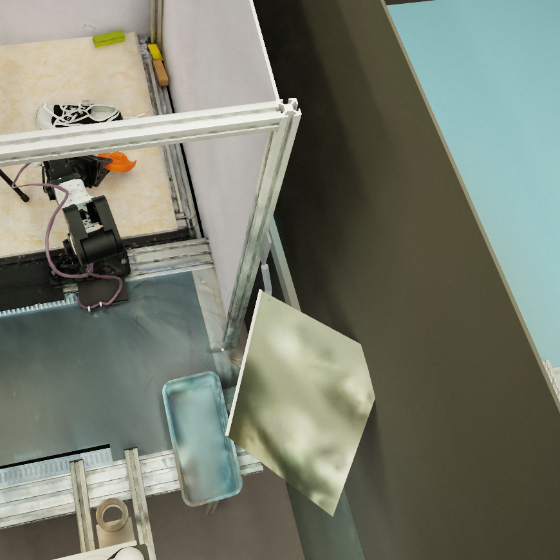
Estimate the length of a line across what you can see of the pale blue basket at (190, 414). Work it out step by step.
Real size ≈ 28.1 cm
Edges: (187, 376), (215, 501)
Size in pixels = √((215 − 187)² + (501 − 376)²) = 128 px
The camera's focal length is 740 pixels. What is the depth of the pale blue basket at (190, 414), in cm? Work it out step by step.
Depth = focal length × real size ÷ size in pixels = 740 × 28.1 ÷ 128 = 162.5 cm
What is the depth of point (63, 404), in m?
1.714
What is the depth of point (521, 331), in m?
0.897
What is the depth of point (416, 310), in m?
1.188
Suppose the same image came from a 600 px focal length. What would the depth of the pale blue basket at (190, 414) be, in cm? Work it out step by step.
Depth = focal length × real size ÷ size in pixels = 600 × 28.1 ÷ 128 = 131.7 cm
